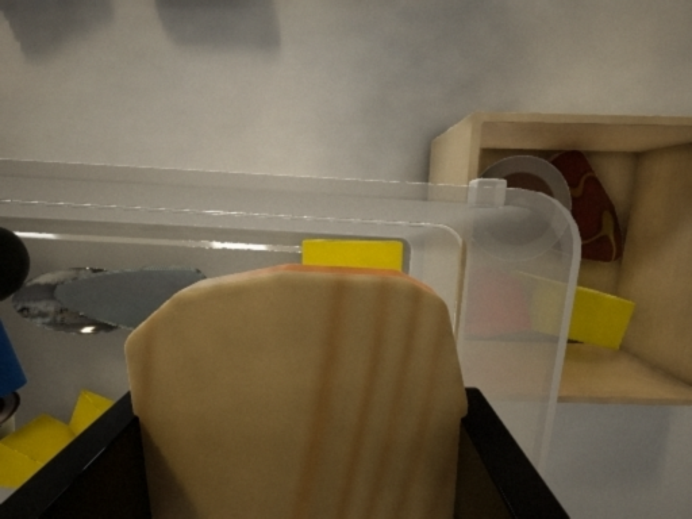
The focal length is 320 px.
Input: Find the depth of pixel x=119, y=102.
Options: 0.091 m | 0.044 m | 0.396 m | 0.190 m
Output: 0.190 m
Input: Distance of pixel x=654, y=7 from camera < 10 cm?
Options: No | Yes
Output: No
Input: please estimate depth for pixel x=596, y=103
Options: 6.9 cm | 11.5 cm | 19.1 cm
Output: 19.1 cm
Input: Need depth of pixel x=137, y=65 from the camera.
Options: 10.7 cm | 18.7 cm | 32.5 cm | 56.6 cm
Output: 18.7 cm
